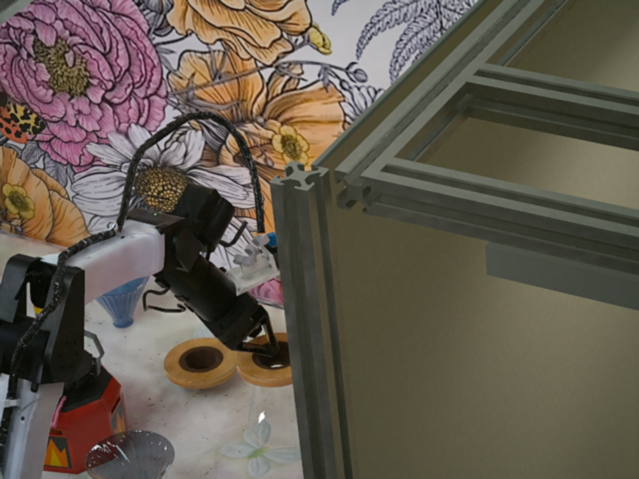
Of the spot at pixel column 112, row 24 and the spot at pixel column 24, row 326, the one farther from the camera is the spot at pixel column 112, row 24.
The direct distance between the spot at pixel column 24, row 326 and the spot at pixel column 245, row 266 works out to 0.38 m.
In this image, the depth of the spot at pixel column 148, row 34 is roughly 3.03 m.
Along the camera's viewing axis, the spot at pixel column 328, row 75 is 2.91 m out.
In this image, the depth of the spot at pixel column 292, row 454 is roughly 2.84 m.
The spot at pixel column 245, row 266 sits 2.76 m from the camera.
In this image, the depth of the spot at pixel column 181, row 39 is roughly 3.01 m.
